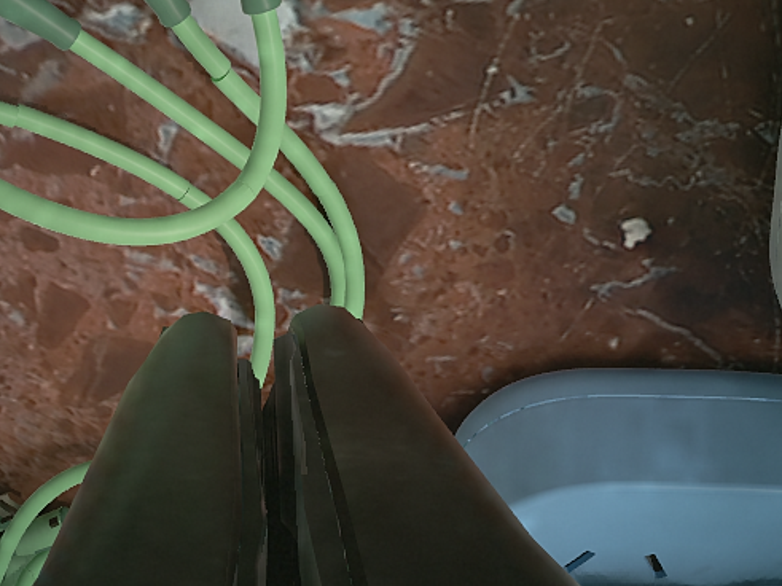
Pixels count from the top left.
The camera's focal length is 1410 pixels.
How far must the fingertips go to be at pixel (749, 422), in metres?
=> about 0.179 meters
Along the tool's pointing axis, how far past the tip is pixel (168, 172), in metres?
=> about 0.121 meters
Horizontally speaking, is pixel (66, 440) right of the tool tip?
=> no
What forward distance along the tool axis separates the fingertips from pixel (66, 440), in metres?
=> about 0.134 meters
